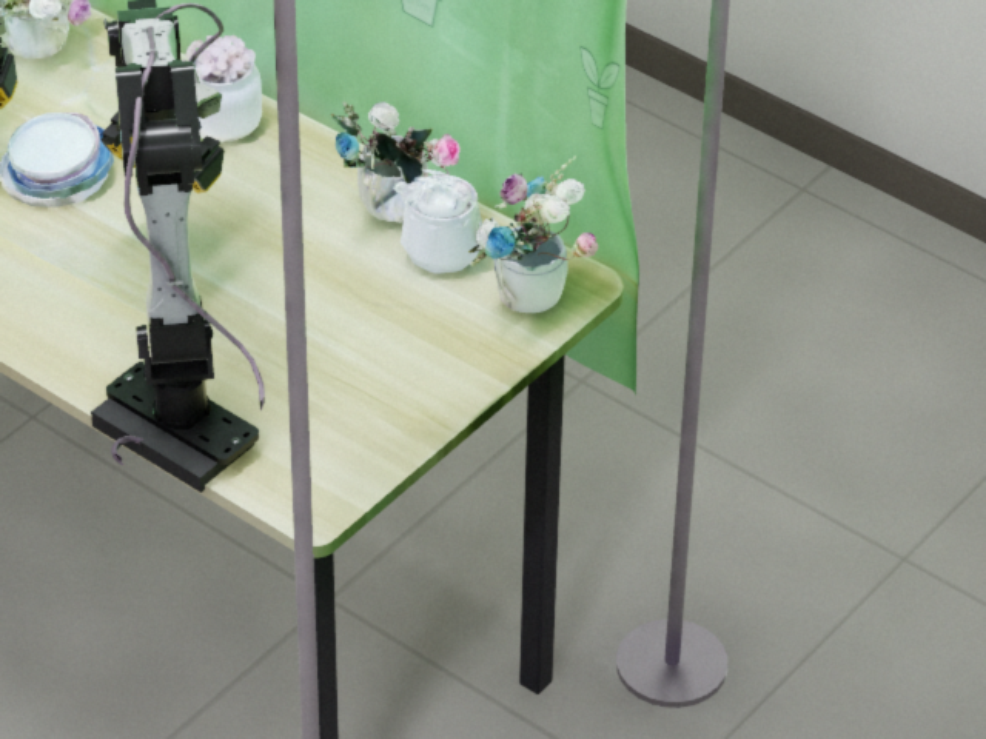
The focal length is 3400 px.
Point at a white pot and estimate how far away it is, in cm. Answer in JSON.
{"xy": [433, 242], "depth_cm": 433.4}
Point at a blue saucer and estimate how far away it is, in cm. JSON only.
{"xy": [105, 160], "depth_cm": 449.3}
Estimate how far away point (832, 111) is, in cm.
564.2
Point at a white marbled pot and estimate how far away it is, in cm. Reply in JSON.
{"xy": [521, 291], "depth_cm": 428.7}
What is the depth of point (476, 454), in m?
5.188
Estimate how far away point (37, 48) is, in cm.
467.2
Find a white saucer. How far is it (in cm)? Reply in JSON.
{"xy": [68, 153], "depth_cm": 447.5}
